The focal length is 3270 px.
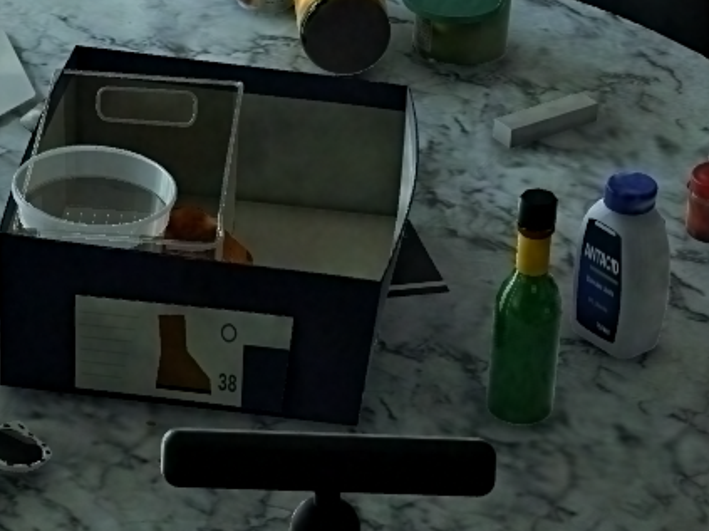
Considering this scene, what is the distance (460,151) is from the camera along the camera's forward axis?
8.868 ft

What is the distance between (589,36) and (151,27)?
38.7 cm

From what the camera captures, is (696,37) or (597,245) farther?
(696,37)

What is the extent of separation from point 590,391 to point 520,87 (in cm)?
47.5

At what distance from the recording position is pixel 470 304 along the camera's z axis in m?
2.496

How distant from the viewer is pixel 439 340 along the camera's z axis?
244.9 cm

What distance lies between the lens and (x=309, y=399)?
233.6 centimetres

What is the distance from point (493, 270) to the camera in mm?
2541

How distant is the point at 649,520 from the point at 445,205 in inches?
17.58

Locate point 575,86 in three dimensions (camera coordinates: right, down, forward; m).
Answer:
(0.191, -0.154, 2.814)

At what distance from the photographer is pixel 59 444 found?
2304 mm

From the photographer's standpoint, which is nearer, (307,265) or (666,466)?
(666,466)

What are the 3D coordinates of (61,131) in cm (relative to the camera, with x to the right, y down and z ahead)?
(-22.7, -10.4, 253.4)

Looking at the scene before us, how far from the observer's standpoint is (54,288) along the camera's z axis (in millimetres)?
2310

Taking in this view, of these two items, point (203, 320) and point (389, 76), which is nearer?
point (203, 320)

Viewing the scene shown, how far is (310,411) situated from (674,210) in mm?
440

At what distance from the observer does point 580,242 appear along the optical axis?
242.7cm

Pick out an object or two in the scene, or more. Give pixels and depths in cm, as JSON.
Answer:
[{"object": "yellow container", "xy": [357, 41], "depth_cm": 278.6}, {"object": "dark blue box", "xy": [336, 268], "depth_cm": 252.6}, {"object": "red lid jar", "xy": [704, 230], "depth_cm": 253.3}]
